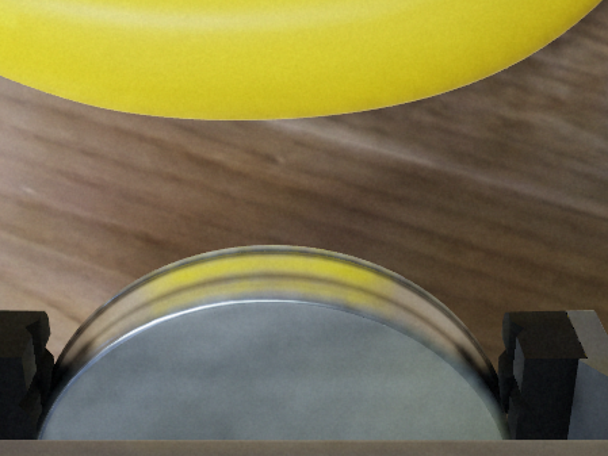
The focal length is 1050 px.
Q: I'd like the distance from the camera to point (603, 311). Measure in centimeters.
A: approximately 25.8cm
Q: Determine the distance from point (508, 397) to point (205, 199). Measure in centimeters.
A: approximately 9.8cm
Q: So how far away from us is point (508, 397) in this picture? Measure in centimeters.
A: approximately 17.5cm
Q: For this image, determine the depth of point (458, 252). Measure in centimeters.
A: approximately 25.2cm
